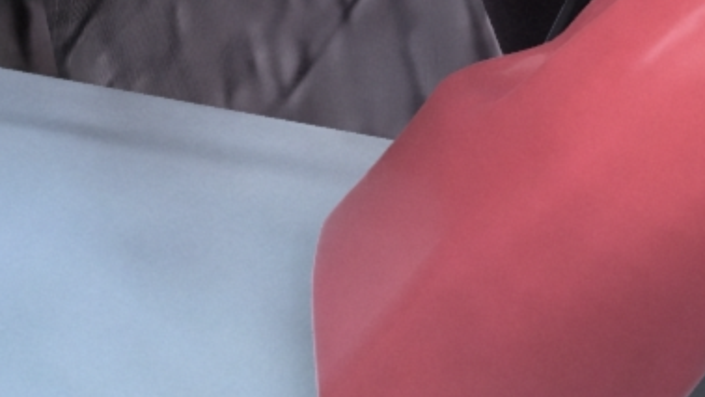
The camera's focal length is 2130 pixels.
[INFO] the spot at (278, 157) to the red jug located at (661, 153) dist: 22.4cm
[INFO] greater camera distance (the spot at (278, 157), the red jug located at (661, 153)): the spot at (278, 157)
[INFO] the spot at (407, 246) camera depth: 65.3cm
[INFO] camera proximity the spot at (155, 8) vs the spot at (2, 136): the spot at (2, 136)
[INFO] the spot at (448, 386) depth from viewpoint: 64.4cm
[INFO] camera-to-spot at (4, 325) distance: 66.5cm
